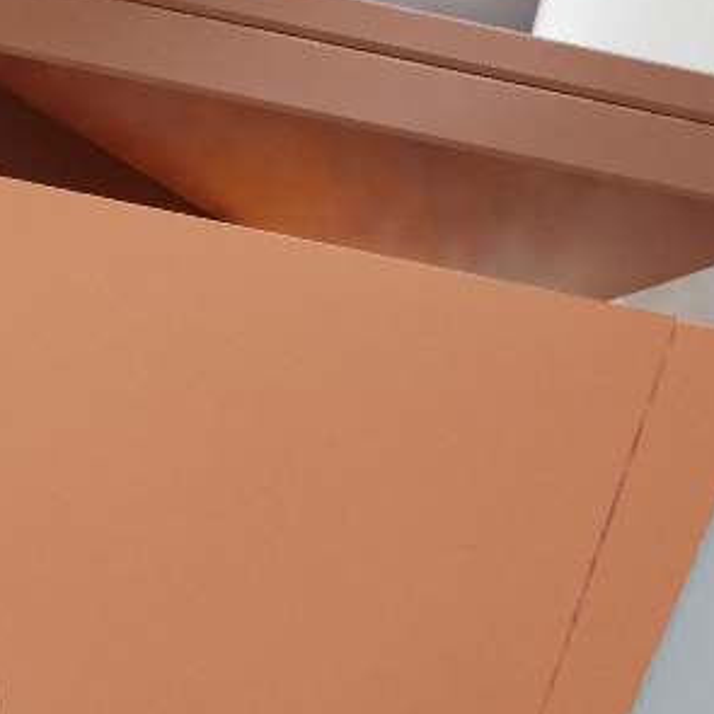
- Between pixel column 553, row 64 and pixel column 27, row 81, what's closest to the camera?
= pixel column 553, row 64
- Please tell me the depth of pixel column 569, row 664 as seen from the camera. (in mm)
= 155
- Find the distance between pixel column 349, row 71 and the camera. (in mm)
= 181
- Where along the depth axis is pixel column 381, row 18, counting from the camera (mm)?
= 180
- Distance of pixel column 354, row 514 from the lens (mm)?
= 176
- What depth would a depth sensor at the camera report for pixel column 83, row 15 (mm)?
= 198
